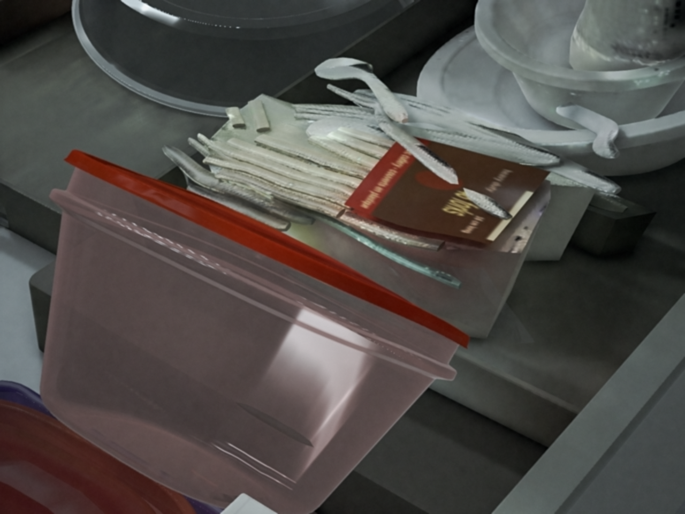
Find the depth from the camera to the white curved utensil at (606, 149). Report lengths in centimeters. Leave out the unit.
62.5

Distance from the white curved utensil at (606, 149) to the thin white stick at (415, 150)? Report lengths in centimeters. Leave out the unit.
9.0

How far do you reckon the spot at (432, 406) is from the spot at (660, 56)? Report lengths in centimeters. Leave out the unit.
22.8

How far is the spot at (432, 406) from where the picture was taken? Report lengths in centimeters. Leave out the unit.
58.8

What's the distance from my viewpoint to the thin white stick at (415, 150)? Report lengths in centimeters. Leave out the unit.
63.7

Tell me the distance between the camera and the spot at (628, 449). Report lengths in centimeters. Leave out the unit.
49.9

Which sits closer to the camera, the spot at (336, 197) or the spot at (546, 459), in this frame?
spot at (546, 459)

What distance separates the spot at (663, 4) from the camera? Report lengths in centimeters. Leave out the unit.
65.6

